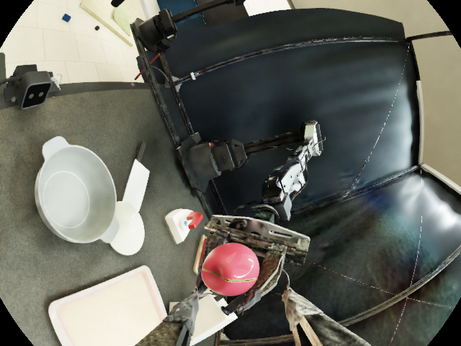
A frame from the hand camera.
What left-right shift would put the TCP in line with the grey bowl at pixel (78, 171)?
left 23.8 centimeters

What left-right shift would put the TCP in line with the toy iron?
left 12.9 centimeters

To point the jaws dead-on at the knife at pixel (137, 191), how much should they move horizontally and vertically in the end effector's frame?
left 20.5 centimeters; down 5.7 centimeters

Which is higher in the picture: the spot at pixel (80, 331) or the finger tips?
the finger tips

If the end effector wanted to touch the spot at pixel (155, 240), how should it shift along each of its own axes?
left 17.4 centimeters; down 16.6 centimeters; forward 21.7 centimeters

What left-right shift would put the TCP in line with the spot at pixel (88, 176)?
left 22.7 centimeters

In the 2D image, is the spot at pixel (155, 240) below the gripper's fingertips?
no

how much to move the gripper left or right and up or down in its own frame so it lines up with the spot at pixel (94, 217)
left 21.2 centimeters; down 3.3 centimeters

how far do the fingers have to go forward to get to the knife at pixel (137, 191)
24.5 centimeters

